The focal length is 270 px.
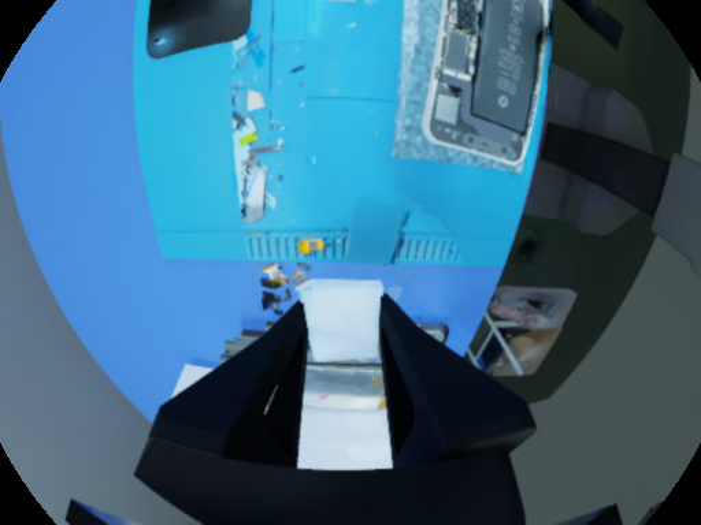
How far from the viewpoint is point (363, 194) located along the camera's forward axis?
16.8cm

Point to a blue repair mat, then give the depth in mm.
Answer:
(418, 222), 179 mm

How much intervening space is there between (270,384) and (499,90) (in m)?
0.180

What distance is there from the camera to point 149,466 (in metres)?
0.030

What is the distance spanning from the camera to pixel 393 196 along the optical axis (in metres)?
0.169

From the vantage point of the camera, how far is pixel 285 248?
18.5 cm

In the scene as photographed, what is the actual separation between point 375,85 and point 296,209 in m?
0.092

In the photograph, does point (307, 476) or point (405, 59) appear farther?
point (405, 59)

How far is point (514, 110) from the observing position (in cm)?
12.6

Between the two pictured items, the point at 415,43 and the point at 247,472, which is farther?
the point at 415,43

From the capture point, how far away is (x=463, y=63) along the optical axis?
11.3cm

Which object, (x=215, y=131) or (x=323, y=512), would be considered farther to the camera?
(x=215, y=131)

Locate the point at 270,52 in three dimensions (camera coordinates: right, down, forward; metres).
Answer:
(-0.045, -0.119, 0.117)

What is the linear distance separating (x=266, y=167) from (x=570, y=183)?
95.1 cm

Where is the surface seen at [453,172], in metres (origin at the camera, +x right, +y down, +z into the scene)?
(0.067, -0.058, 0.160)

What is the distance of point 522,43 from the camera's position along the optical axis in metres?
0.101

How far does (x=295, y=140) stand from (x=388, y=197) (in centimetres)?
6.8

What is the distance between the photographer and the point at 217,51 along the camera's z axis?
0.113 m
